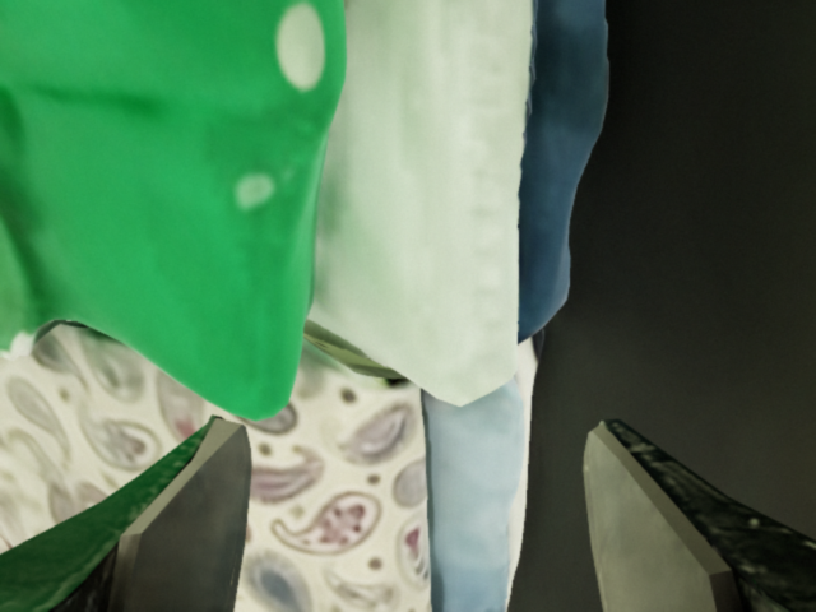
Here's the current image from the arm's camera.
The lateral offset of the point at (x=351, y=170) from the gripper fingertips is 0.6 in to the left.
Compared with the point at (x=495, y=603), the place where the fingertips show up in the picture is higher.
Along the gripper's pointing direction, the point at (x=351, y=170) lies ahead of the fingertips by 4.5 in.
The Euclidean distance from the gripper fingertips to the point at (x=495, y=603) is 8.5 in.
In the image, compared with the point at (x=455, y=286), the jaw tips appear lower.
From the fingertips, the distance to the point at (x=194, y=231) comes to 3.7 in.
